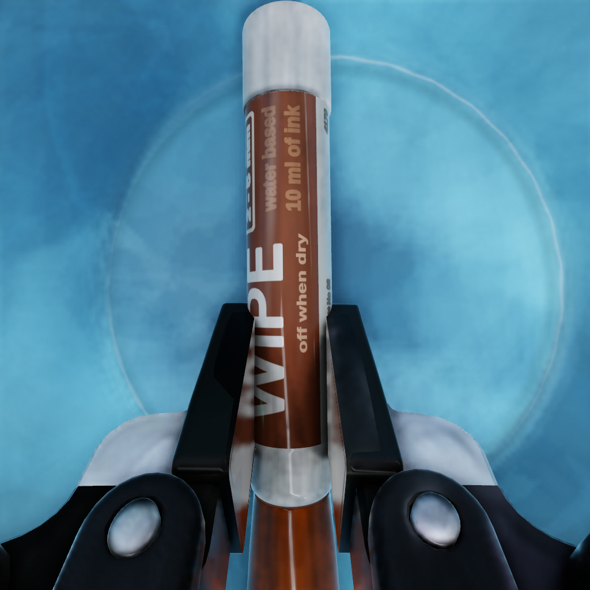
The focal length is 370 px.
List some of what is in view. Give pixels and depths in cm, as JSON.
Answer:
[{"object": "brown marker", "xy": [278, 40], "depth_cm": 6.8}]

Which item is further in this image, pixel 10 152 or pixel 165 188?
pixel 165 188

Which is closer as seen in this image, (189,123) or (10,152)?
(10,152)

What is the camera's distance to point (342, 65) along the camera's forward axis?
0.094 metres

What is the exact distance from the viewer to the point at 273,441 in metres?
0.067

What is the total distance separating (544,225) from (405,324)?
43 mm

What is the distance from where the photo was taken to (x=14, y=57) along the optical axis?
0.062 meters

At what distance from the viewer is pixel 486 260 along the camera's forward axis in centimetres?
9.6

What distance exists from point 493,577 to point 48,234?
95 mm

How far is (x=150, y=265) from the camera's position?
9.7 centimetres

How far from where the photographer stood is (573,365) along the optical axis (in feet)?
0.303

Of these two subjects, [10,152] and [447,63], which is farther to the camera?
[447,63]

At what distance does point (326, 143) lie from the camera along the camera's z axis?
73 millimetres

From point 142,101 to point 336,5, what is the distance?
0.048 meters

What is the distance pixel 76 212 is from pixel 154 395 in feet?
0.162

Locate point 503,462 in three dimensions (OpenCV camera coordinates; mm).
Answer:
(53, 43, 96)

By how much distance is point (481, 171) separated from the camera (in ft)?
0.311

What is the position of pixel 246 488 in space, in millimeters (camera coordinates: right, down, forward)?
(-8, 31, 60)
